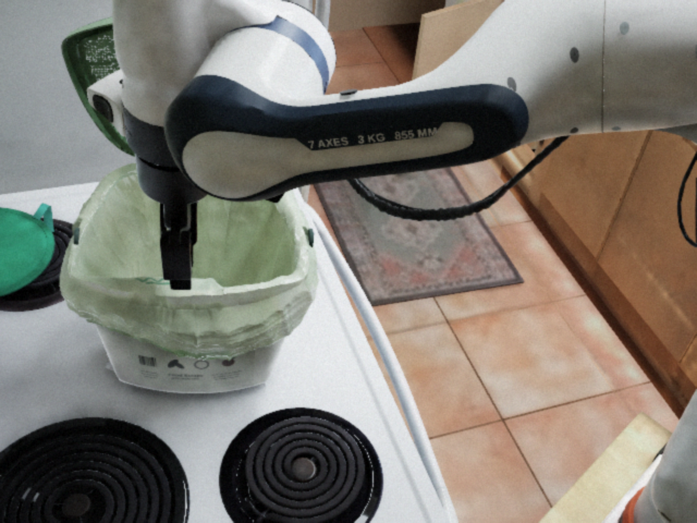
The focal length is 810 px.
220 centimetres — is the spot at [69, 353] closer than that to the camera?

Yes.

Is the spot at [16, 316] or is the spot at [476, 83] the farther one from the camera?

The spot at [16, 316].

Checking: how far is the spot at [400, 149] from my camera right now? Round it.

56 centimetres.

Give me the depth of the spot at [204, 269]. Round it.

108 centimetres.

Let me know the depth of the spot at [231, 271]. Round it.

107 centimetres.

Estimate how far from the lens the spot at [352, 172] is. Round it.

58 centimetres.

